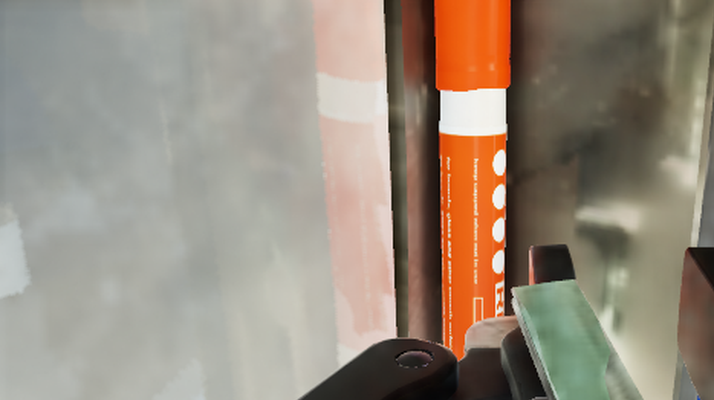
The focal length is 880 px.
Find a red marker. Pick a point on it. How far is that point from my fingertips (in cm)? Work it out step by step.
Where the fingertips would meet: pixel (623, 292), depth ≈ 17.1 cm
Red marker: pixel (470, 191), depth ≈ 21.3 cm
Forward = object depth - fingertip depth = 21.3 - 17.1 = 4.2 cm
Right of the fingertips ≈ -3.1 cm
Down from the fingertips ≈ -2.4 cm
Distance = sqrt(forward^2 + right^2 + down^2) = sqrt(4.2^2 + (-3.1)^2 + (-2.4)^2) = 5.7 cm
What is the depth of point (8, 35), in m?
0.118
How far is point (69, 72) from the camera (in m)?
0.127
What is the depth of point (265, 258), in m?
0.176
